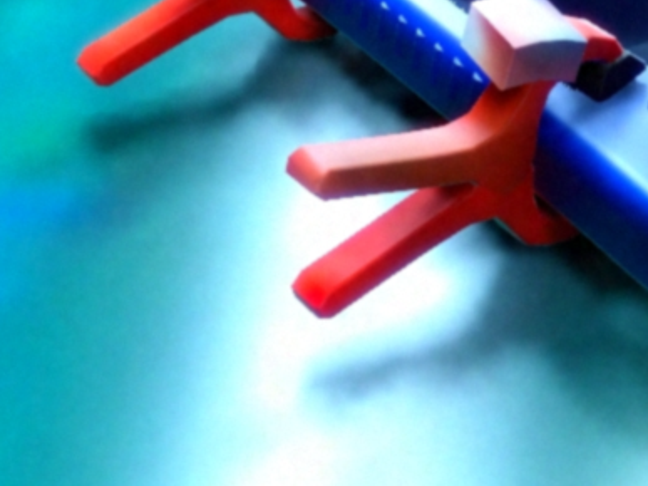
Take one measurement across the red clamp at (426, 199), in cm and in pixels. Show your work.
True size ≈ 9.3 cm
Edge pixels: (303, 303), (617, 41)
Size in the image = √((617 − 303)² + (303 − 41)²) = 409 px
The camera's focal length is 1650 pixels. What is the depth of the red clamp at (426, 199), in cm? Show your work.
Depth = focal length × true size ÷ size in the image = 1650 × 9.3 ÷ 409 = 37.5 cm
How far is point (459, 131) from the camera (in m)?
0.371
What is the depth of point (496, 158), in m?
0.372
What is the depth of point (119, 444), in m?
0.349
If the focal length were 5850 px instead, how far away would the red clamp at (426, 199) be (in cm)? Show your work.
Depth = focal length × true size ÷ size in the image = 5850 × 9.3 ÷ 409 = 133.0 cm
